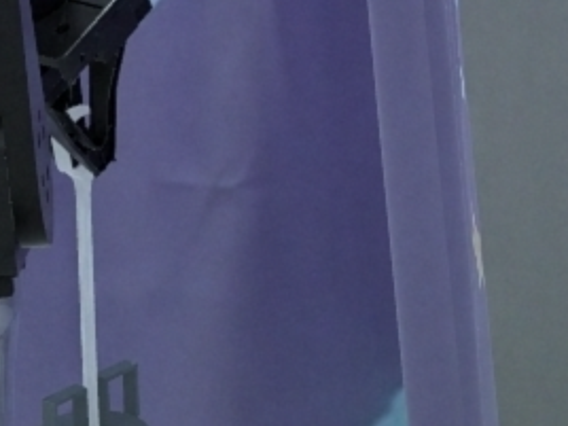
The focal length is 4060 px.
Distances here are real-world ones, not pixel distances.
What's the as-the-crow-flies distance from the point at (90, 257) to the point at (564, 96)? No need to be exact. 1.2 m
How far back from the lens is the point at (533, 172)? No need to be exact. 3.0 m
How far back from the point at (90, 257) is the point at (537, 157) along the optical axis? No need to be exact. 1.2 m
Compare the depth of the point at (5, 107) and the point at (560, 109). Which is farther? The point at (560, 109)
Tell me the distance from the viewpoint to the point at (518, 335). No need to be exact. 3.0 m
